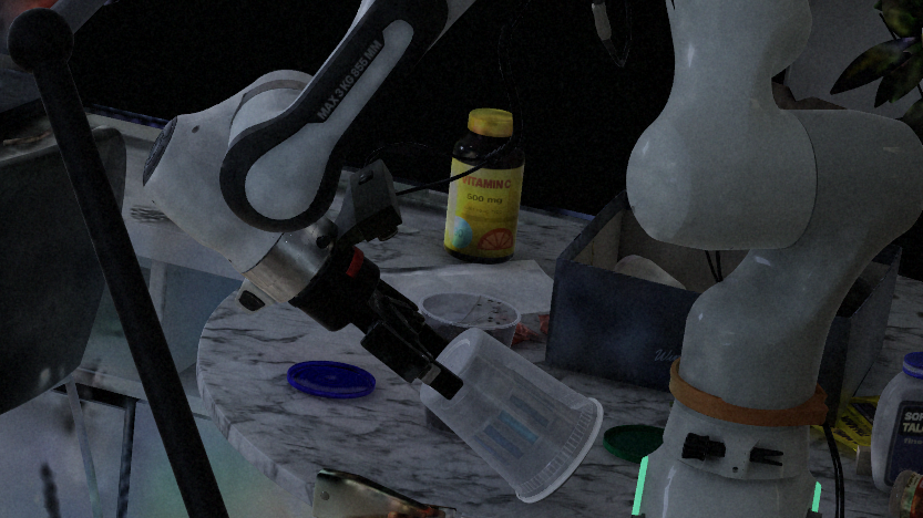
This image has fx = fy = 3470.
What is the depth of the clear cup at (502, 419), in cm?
314.6
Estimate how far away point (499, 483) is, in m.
3.246
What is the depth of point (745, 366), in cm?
273.0
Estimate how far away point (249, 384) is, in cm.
340.9
